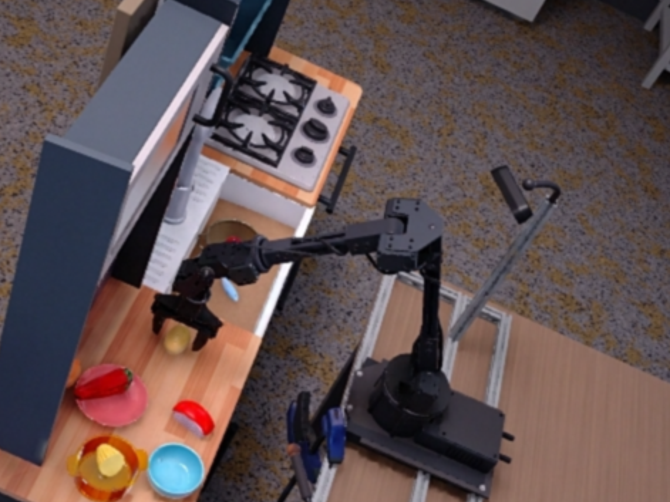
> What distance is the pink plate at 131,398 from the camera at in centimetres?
141 cm
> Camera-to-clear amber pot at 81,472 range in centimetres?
131 cm
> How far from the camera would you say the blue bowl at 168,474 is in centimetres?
135 cm
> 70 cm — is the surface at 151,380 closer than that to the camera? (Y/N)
N
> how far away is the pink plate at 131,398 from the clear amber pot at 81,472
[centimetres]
13 cm
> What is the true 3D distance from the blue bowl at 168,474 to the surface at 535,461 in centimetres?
57 cm
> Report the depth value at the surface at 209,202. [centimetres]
171 cm
